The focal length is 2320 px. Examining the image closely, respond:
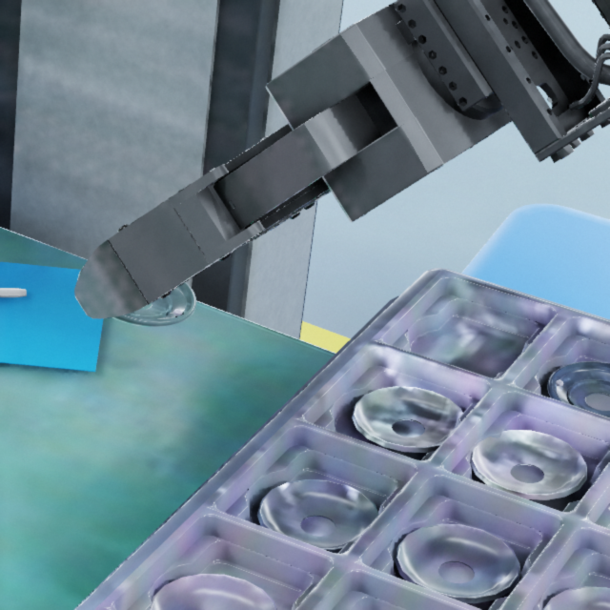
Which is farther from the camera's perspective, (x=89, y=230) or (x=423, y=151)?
(x=89, y=230)

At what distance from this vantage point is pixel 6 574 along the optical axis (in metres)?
0.88

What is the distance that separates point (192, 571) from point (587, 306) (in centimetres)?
89.3

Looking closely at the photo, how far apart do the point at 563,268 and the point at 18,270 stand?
728 mm

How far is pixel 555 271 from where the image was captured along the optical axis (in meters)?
1.71

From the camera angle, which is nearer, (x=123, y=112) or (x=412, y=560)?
(x=412, y=560)

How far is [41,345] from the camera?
100.8cm

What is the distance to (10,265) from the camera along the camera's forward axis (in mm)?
1063

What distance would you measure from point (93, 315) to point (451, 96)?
0.17m

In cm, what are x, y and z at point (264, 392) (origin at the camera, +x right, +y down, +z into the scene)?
(-1.7, 3.8, 100.1)

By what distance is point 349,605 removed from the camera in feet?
2.62

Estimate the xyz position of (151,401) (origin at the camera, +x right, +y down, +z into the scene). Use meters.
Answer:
(-0.065, 0.041, 0.985)

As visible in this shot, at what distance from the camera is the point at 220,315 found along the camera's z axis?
1.05 metres

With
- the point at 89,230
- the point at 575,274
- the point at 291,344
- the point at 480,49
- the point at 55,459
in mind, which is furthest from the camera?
the point at 575,274

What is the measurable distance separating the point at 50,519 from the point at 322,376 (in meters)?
0.12

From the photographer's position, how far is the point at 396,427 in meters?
0.91

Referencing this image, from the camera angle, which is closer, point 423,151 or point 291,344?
point 423,151

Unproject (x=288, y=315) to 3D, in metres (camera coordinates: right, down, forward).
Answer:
(-0.009, 0.006, 1.184)

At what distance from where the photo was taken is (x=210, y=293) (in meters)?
1.12

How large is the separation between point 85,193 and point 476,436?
0.31 meters

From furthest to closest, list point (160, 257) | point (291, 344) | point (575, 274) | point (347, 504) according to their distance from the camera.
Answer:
point (575, 274) → point (291, 344) → point (347, 504) → point (160, 257)

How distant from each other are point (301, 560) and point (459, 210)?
189.9 centimetres

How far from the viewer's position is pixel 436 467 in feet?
2.83
